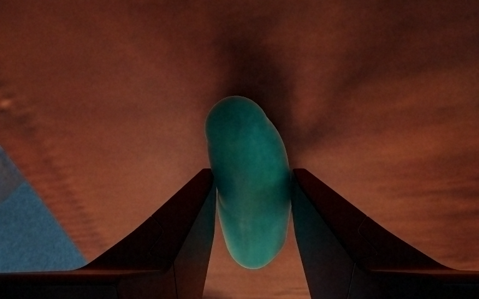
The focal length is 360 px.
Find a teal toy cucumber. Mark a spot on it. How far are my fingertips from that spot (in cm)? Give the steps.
Where the fingertips would meet: pixel (248, 182), depth ~ 12.0 cm
Teal toy cucumber: pixel (240, 147), depth ~ 9.8 cm
Ahead = object depth - fingertip depth = 9.8 - 12.0 = -2.2 cm
Right of the fingertips ~ -0.3 cm
Down from the fingertips ~ -1.2 cm
Total distance = sqrt(ahead**2 + right**2 + down**2) = sqrt((-2.2)**2 + (-0.3)**2 + (-1.2)**2) = 2.5 cm
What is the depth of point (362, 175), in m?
0.127
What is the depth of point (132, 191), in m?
0.151
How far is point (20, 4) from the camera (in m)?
0.107
